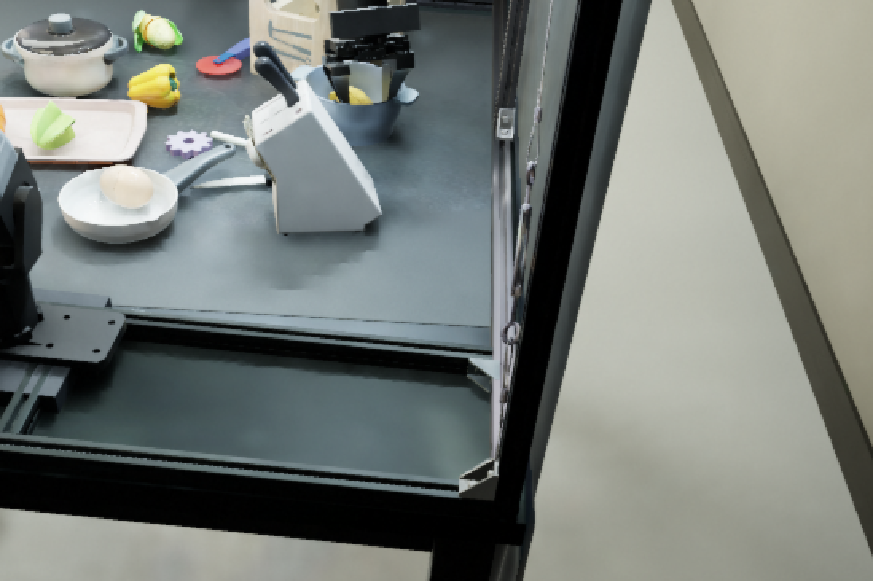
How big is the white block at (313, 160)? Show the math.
True size ≈ 13.4 cm
Edge pixels: (298, 101), (332, 232)
Size in the image = √((332 - 298)² + (232 - 101)²) = 135 px
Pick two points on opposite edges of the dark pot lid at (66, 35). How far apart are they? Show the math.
True size ≈ 11.1 cm
Edge pixels: (17, 35), (111, 35)
Size in the image = 111 - 17 = 94 px
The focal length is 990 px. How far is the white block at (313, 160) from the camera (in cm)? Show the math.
Distance from the camera = focal length · true size / size in the image = 990 · 13.4 / 135 = 98.3 cm
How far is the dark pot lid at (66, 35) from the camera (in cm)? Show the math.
Distance from the camera = focal length · true size / size in the image = 990 · 11.1 / 94 = 116.9 cm
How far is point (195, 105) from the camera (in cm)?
122.3
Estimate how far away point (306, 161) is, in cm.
95.7
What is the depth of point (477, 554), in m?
0.809
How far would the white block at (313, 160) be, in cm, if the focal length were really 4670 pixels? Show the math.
Distance from the camera = focal length · true size / size in the image = 4670 · 13.4 / 135 = 463.5 cm
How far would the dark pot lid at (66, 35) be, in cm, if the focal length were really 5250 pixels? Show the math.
Distance from the camera = focal length · true size / size in the image = 5250 · 11.1 / 94 = 619.9 cm
